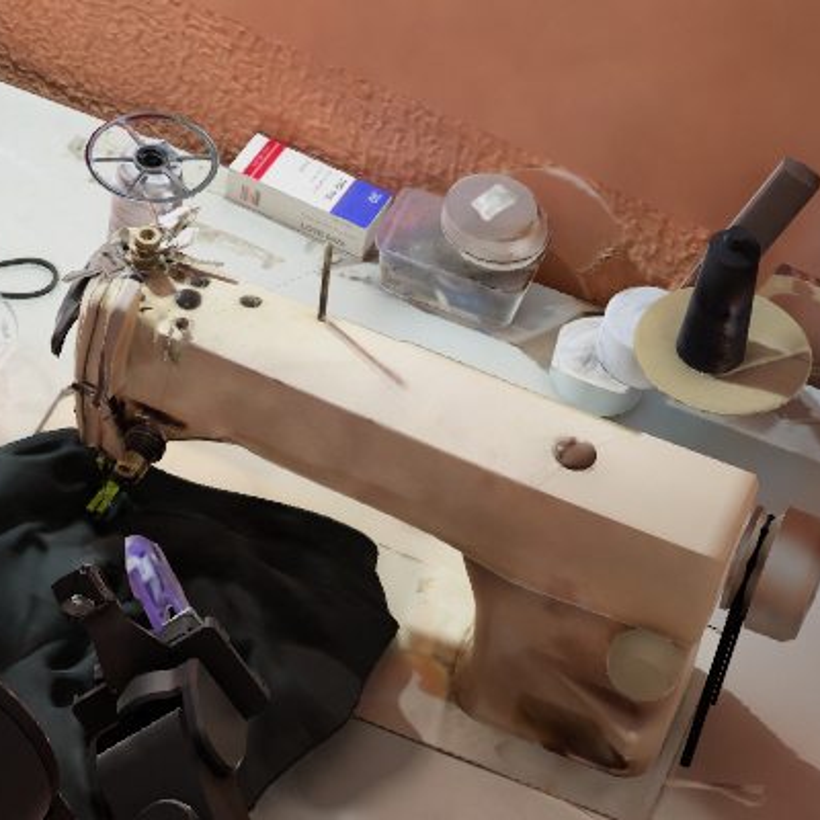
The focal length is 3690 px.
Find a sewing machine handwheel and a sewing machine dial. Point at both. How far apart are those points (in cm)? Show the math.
Sewing machine handwheel: pixel (802, 544), depth: about 223.0 cm
Sewing machine dial: pixel (648, 665), depth: about 226.0 cm
Offset across the image: about 11.7 cm
Depth offset = 226.0 - 223.0 = 3.0 cm
Distance = sqrt(offset across the image^2 + depth offset^2) = sqrt(11.7^2 + 3.0^2) = 12.1 cm
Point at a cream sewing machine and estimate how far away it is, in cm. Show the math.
Position in the image: (480, 470)
Edges: (76, 332), (721, 686)
Size in the image = sqrt((721 - 76)^2 + (686 - 332)^2) = 736 px
Physical size: about 49.0 cm
Distance = focal length * physical size / size in the image = 3690 * 49.0 / 736 = 245.7 cm
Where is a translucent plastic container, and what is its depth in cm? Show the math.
Position in the image: (486, 210)
Edges: (456, 182), (533, 260)
Size in the image = sqrt((533 - 456)^2 + (260 - 182)^2) = 110 px
Physical size: about 7.7 cm
Distance = focal length * physical size / size in the image = 3690 * 7.7 / 110 = 258.3 cm
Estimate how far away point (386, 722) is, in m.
2.367
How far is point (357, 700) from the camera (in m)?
2.348
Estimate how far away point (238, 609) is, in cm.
232.6
